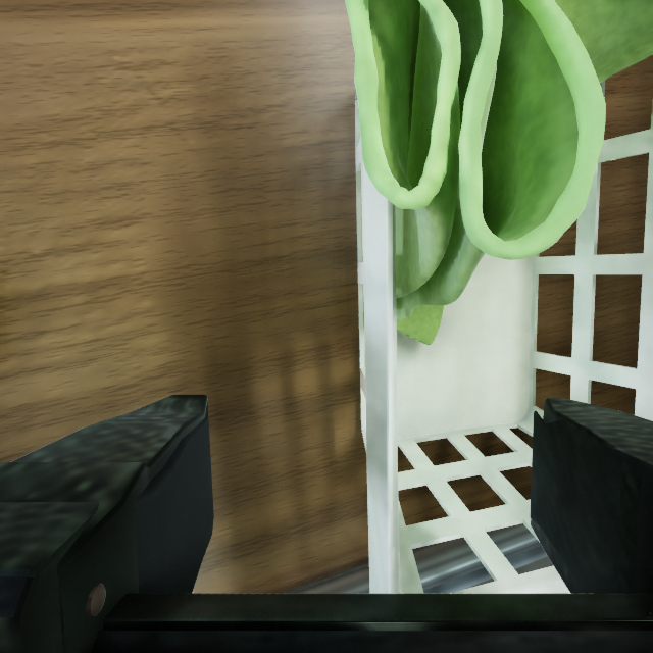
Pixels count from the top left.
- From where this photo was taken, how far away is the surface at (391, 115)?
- 5.8cm
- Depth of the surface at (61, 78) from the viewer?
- 10.9cm
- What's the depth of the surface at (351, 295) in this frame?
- 13.6cm
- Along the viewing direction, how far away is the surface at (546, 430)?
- 7.4cm
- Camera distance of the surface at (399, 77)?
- 6.1cm
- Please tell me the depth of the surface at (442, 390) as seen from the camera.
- 14.5cm
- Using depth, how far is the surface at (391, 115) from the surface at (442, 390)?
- 10.3cm
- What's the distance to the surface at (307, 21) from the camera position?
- 12.4cm
